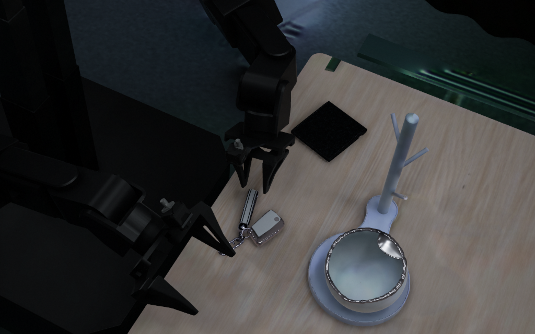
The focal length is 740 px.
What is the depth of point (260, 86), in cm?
114.3
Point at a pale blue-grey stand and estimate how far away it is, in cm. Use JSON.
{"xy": [383, 211], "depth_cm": 130.4}
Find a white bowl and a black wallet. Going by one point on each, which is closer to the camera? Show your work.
White bowl: pixel (361, 254), depth ≈ 123.8 cm
Black wallet: pixel (335, 124), depth ≈ 142.6 cm
Depths: 123.8 < 142.6
Answer: white bowl
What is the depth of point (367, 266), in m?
1.235
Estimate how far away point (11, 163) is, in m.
1.033
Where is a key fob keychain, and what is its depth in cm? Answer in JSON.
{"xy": [266, 224], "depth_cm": 128.1}
